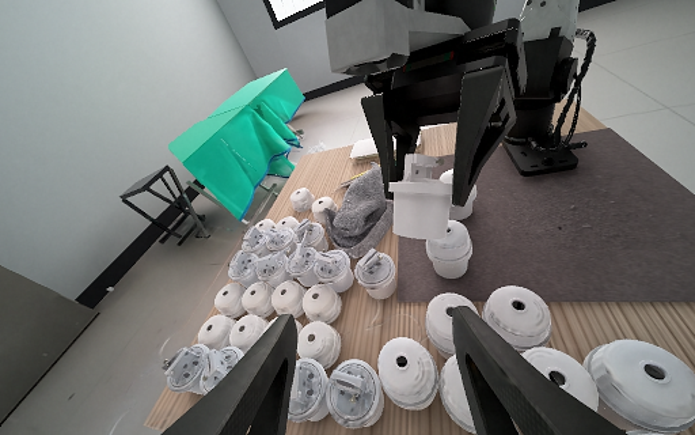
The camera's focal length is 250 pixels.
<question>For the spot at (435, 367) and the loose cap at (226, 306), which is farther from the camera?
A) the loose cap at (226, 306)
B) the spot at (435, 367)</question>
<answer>A</answer>
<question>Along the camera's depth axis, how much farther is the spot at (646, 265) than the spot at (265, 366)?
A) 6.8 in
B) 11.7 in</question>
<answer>A</answer>
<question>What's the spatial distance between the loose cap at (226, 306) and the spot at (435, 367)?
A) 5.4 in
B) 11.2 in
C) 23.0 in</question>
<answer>B</answer>
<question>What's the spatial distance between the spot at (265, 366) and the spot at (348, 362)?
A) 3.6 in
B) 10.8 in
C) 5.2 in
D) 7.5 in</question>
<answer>D</answer>
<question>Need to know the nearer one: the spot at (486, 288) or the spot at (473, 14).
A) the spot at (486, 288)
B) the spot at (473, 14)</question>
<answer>B</answer>
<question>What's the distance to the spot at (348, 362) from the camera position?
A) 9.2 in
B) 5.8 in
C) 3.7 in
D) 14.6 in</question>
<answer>A</answer>
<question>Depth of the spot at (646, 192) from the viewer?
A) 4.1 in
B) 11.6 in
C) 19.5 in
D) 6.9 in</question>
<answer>B</answer>
